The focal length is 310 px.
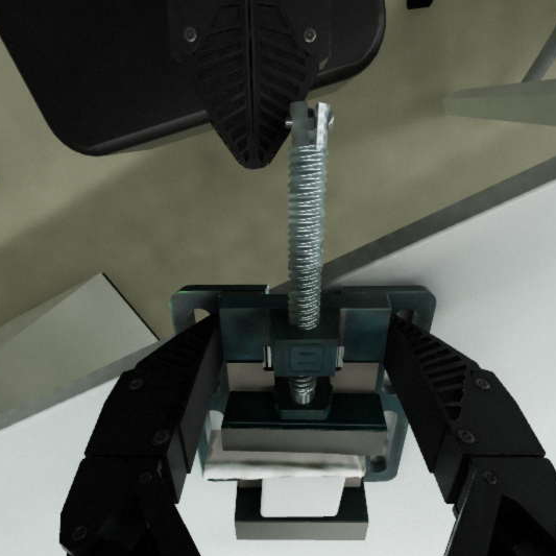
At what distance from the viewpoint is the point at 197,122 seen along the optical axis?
52.4 centimetres

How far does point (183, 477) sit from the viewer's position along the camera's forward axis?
0.11 meters

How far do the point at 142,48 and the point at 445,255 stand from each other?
0.55 m

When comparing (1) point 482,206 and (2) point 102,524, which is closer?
(2) point 102,524

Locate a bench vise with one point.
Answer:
(332, 414)

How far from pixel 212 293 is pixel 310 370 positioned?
0.207ft

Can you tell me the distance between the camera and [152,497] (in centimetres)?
8.0

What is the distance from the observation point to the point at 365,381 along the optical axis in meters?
0.16

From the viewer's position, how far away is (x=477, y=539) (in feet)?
0.23

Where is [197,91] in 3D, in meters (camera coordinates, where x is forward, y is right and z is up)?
(0.121, -0.031, 0.073)

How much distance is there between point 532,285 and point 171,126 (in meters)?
0.55

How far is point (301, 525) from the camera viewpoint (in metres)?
0.18

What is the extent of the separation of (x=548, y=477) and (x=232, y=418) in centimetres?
11.7

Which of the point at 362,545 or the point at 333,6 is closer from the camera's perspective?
the point at 362,545

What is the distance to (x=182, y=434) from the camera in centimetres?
10.2

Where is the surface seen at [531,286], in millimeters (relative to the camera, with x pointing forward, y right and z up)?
(161, 135, -4)

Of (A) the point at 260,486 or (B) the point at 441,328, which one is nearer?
(B) the point at 441,328

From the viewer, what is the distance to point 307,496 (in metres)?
0.17
